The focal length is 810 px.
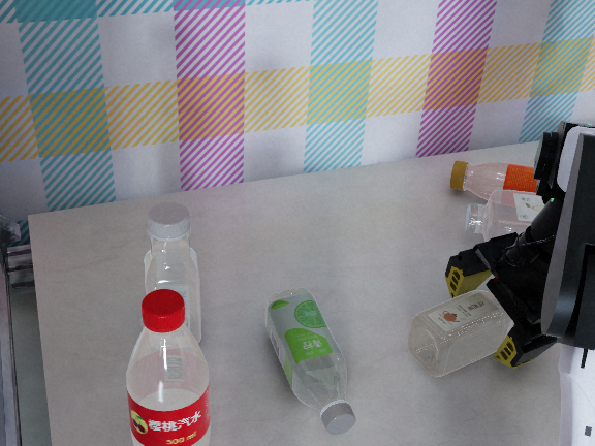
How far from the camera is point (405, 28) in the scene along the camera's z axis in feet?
3.497

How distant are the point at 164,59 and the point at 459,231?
431 millimetres

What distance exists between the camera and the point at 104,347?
86.1cm

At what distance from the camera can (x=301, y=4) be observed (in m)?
0.999

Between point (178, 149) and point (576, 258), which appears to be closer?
point (576, 258)

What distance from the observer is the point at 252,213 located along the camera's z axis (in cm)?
106.5

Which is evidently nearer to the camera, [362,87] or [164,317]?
[164,317]

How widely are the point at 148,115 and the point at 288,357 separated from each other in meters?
0.388

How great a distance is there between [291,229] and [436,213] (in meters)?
0.200

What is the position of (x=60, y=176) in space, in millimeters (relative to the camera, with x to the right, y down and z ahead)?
(-299, -59, 1029)

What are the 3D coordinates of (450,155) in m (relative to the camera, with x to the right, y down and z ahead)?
(0.228, -0.101, 1.206)

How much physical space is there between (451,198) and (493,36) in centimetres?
23.2

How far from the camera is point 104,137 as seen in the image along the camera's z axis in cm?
101.8

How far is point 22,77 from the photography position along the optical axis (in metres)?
0.940

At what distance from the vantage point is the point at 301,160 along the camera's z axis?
3.725 feet

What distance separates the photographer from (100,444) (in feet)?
2.500

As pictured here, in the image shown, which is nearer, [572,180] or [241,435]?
[572,180]
